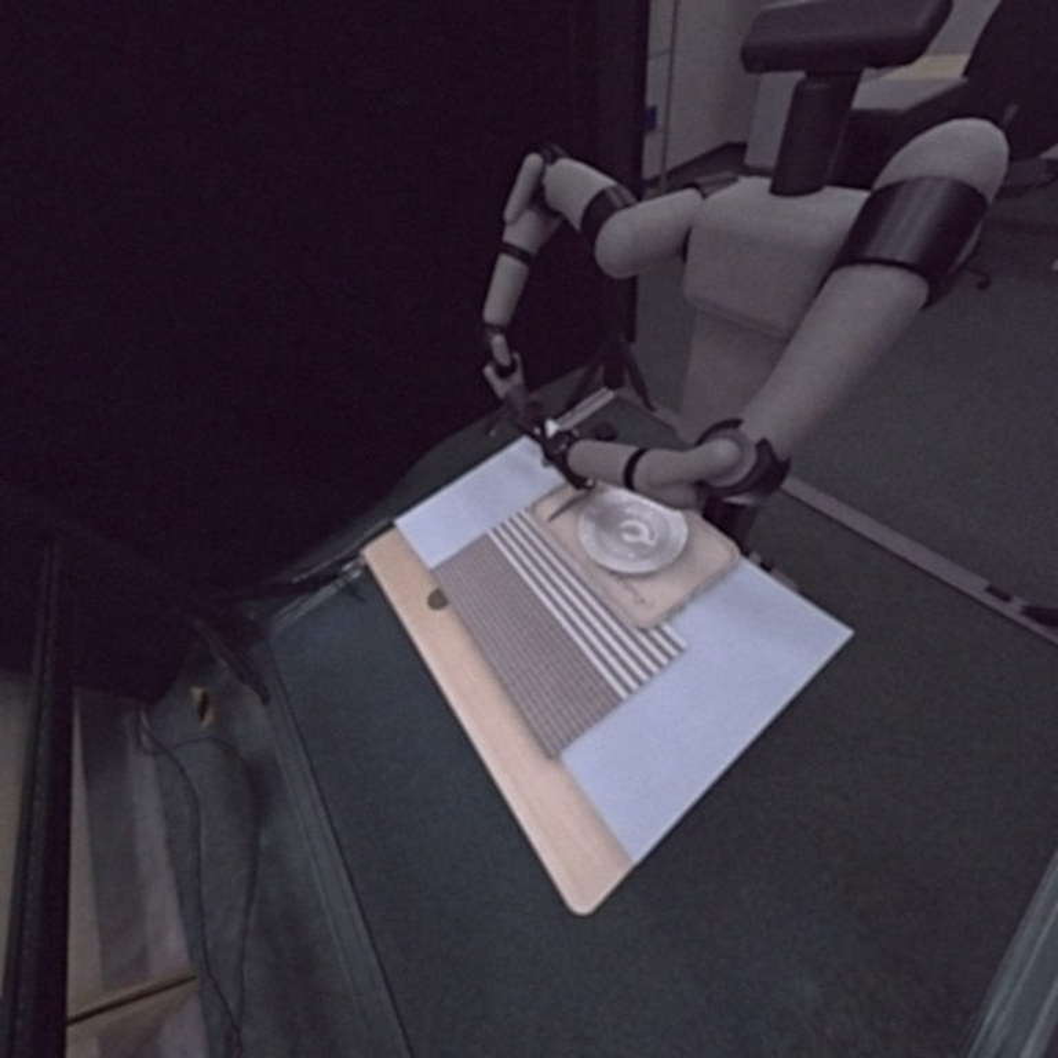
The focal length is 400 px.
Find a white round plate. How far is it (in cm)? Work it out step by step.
Position in the image: (648, 537)
Opposite edges: (581, 515), (679, 553)
Span in pixels = sqrt((679 - 581)^2 + (553 - 515)^2) = 105 px
Actual span: about 20.6 cm
Distance = focal length * actual span / span in pixels = 400 * 20.6 / 105 = 78.5 cm
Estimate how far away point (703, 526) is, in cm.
80.9
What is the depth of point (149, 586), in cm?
119.8
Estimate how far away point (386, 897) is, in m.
1.06
